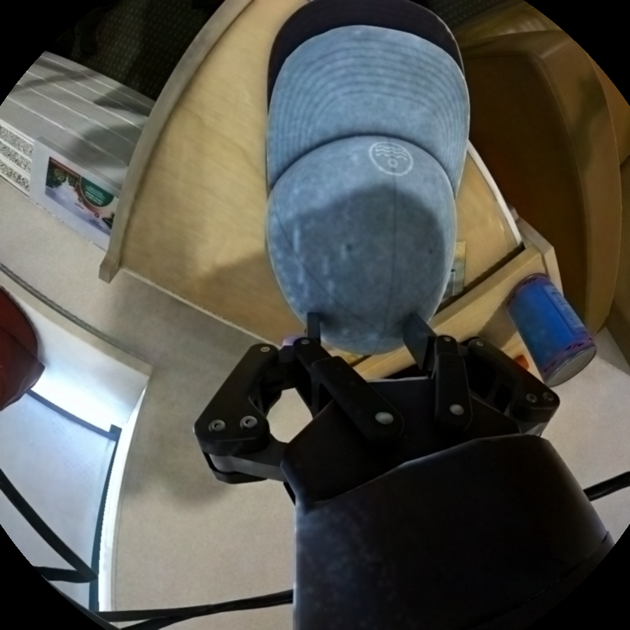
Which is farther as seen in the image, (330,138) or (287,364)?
(330,138)

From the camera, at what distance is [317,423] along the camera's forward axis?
0.076m

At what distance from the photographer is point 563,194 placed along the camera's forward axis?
219mm

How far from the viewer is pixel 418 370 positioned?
1.094 ft

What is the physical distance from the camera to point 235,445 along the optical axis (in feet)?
0.222

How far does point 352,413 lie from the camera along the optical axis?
0.244ft

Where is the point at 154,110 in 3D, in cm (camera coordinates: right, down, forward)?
(-13.5, -17.1, 14.0)

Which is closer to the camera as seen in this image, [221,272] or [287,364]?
[287,364]

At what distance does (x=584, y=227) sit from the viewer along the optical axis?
21.3 cm

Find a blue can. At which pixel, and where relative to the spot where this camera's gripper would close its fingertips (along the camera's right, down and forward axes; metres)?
[528, 310], offset (0.204, -0.010, 0.050)

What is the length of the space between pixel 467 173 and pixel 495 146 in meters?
0.289

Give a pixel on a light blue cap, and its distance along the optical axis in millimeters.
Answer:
[366, 239], 133 millimeters

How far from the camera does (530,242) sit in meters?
0.226

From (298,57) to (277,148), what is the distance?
69 millimetres

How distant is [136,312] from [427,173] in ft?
1.362

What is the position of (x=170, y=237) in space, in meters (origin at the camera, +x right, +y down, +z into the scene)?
(-0.154, -0.083, 0.239)

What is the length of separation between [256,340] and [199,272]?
0.803 feet

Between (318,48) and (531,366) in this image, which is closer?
(318,48)

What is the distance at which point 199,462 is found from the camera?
0.965 feet
